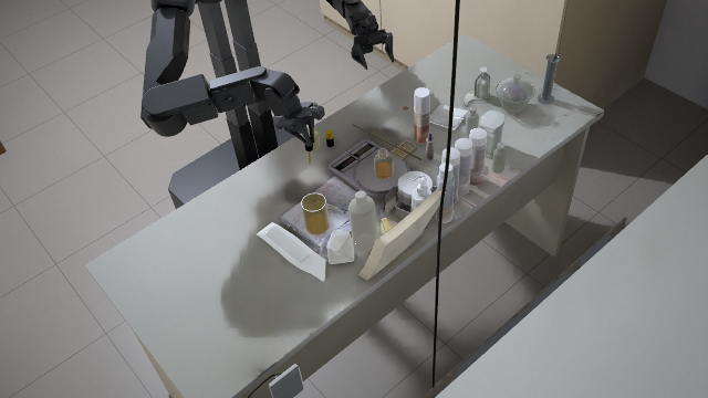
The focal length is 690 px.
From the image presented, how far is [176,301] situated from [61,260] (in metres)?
1.31

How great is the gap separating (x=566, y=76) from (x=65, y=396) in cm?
227.1

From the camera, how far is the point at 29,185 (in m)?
3.19

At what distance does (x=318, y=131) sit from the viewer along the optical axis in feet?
7.24

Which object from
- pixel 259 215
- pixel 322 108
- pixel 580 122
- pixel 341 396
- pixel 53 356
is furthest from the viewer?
pixel 53 356

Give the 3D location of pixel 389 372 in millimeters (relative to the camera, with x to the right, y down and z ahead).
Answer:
(126, 609, 2439)

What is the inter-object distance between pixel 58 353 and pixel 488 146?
1.75 m

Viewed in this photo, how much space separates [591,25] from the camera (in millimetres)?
2732

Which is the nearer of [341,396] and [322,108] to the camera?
[322,108]

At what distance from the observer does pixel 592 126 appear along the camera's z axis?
320.5cm

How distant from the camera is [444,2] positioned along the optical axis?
3.01 m

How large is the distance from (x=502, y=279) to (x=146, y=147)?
1.78m

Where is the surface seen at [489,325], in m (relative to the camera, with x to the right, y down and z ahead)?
(0.496, 0.463, 2.537)

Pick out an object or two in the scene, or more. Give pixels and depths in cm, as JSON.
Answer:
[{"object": "open clear glass bottle", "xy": [383, 165], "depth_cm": 195.2}, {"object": "candy dish lid", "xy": [506, 88], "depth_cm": 214.3}, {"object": "measuring cylinder", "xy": [549, 76], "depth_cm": 215.2}, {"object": "large white plastic bottle", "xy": [362, 232], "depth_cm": 180.3}]

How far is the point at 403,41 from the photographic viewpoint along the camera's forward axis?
3.40 m

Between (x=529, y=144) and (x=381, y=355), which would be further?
(x=381, y=355)

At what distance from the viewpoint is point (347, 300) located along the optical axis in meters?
1.77

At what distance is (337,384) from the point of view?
2.42 metres
